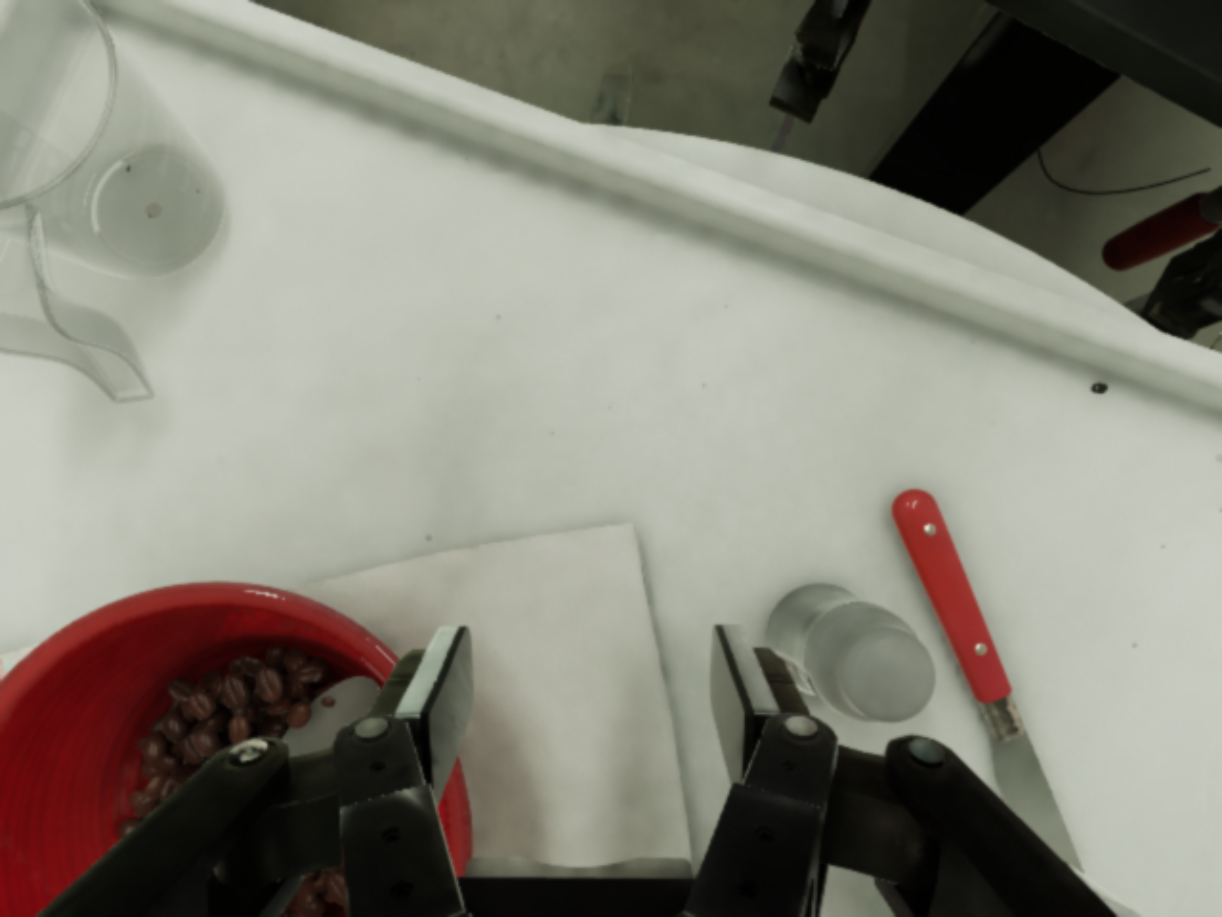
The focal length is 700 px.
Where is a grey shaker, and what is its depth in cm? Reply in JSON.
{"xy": [802, 629], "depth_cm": 24.8}
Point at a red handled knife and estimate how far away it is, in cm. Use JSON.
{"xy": [1011, 757], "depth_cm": 27.3}
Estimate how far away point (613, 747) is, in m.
0.27
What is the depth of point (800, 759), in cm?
11.1
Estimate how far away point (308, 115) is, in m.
0.30
